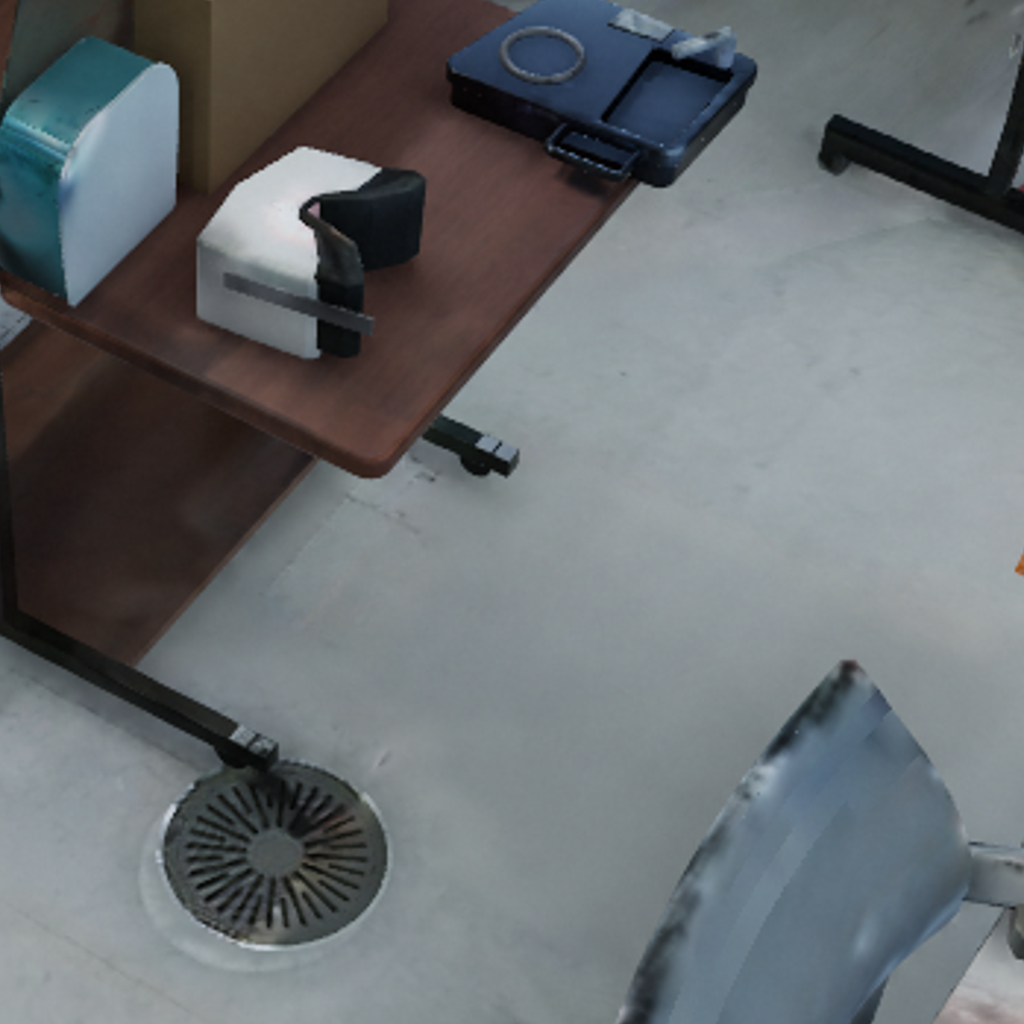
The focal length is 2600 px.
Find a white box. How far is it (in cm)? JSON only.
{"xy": [300, 256], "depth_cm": 218.3}
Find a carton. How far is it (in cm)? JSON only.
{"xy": [262, 7], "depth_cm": 229.4}
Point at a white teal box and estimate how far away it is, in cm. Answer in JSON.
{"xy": [101, 133], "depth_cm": 217.5}
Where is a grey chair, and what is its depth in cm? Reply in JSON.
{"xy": [849, 802], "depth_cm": 177.2}
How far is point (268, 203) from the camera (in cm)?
222.5
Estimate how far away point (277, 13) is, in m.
2.324
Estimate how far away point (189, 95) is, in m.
2.299
